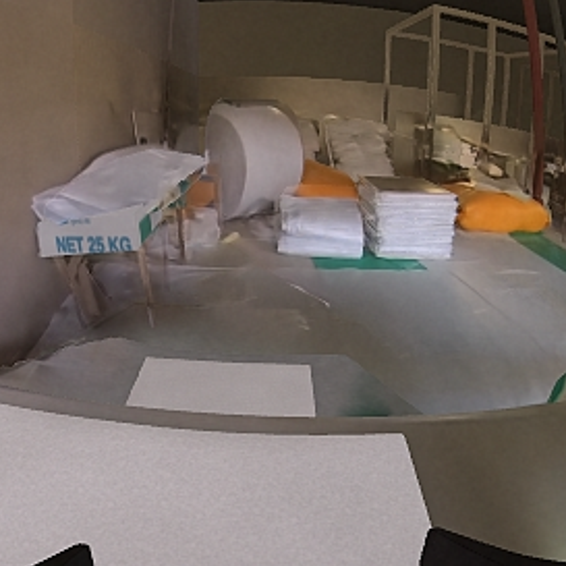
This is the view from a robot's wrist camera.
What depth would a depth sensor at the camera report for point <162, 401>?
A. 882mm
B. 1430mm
A.
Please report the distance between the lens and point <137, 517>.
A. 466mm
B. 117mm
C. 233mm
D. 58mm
C.
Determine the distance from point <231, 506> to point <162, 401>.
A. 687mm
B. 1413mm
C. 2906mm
A.
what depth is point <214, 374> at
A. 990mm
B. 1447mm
A.
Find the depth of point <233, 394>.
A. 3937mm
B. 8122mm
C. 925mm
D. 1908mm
C.
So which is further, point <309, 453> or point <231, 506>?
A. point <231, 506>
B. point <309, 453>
B.
